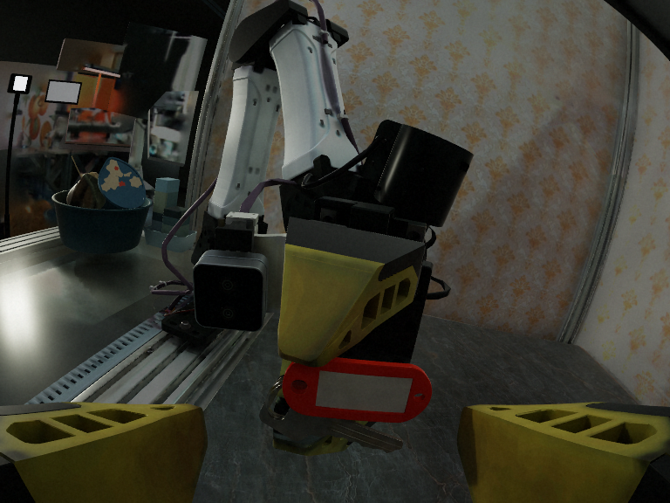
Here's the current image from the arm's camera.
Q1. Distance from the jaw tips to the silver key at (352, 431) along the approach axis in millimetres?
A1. 19 mm

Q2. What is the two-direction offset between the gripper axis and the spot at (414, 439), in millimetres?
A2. right: 85 mm, then down: 181 mm

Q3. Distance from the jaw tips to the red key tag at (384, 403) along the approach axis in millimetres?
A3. 17 mm

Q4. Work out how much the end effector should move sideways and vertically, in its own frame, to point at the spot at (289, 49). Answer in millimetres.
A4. left: 47 mm, then up: 224 mm

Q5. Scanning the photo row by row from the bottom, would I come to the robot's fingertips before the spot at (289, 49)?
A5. yes

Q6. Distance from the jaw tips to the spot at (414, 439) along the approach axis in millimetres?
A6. 209 mm

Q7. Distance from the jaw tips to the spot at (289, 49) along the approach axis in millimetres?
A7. 253 mm

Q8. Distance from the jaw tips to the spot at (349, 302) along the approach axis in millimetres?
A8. 21 mm

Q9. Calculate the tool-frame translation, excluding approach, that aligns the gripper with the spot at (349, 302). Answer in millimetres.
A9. right: 5 mm, then up: 30 mm

